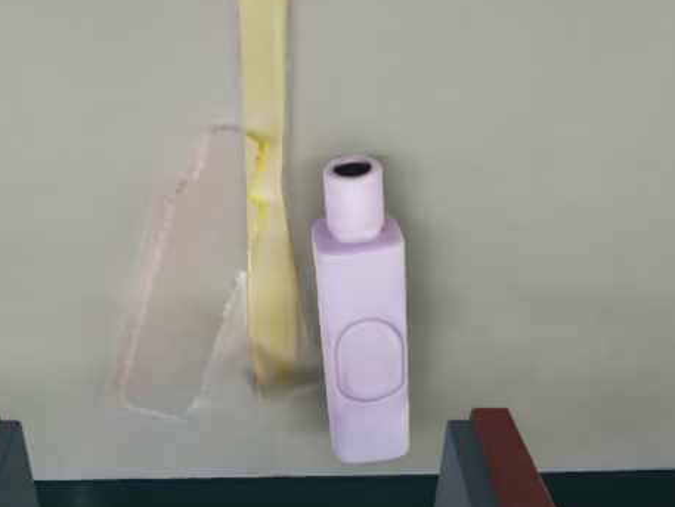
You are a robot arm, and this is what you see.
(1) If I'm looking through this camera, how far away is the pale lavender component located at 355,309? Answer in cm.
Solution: 12.9
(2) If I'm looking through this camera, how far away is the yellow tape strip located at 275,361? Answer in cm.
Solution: 15.0
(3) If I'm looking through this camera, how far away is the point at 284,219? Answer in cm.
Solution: 13.4
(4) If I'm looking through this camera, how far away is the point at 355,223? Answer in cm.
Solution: 12.3
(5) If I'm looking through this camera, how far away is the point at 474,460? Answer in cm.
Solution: 9.0
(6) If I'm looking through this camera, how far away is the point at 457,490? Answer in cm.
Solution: 9.1
